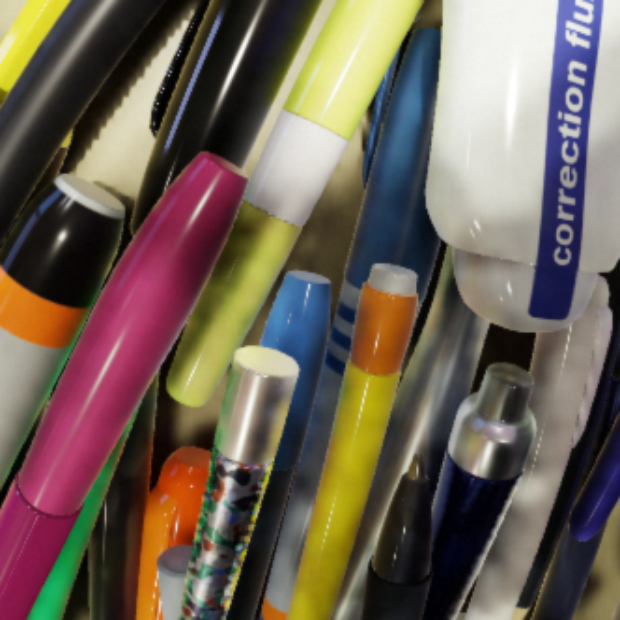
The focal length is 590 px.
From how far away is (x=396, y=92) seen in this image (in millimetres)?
77

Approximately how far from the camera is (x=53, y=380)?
0.234ft

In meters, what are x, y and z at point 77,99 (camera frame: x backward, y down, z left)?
(-0.063, -0.026, 0.027)

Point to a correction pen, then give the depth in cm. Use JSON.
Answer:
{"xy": [553, 187], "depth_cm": 6.4}

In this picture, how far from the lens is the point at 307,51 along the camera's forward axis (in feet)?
0.268

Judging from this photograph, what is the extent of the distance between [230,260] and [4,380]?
0.112 ft

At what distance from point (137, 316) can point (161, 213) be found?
0.011m

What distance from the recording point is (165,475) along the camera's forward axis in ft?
0.295

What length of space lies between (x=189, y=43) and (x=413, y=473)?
6.9 cm

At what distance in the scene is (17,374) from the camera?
0.214 feet

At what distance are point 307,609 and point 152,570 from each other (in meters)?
0.028

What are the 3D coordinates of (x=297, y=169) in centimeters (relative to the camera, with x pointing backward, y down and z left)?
(-7.7, -1.9, 0.1)

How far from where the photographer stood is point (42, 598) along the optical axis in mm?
85

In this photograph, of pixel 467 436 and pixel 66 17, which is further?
pixel 467 436

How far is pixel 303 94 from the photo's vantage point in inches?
2.95

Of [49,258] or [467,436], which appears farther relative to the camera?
[467,436]

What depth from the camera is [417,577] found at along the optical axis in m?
0.085
